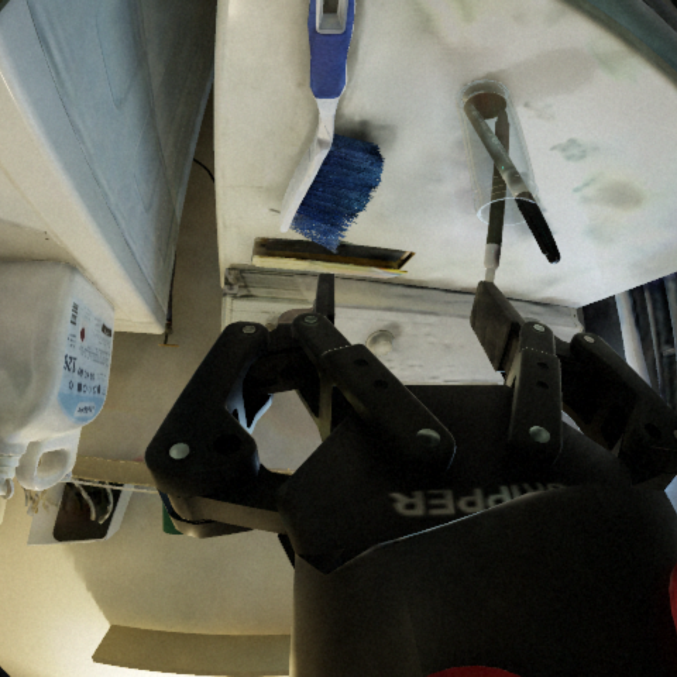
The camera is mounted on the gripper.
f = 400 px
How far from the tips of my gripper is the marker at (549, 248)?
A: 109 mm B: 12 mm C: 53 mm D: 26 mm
A: 109 mm
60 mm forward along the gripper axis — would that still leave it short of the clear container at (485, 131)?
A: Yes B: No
A: Yes
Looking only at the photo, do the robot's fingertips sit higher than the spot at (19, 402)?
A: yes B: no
A: yes
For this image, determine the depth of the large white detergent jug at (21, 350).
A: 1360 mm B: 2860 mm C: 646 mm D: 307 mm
D: 307 mm
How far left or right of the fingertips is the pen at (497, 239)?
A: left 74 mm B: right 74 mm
B: right 74 mm
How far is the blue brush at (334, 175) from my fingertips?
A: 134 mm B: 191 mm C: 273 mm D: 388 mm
B: 191 mm
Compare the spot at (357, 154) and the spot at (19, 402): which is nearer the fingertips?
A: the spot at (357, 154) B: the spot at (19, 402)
A: the spot at (357, 154)
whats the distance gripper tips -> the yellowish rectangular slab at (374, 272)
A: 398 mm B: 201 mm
A: 398 mm
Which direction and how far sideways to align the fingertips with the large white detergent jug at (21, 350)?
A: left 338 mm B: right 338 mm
A: left 338 mm
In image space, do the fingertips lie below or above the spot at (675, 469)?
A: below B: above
B: above
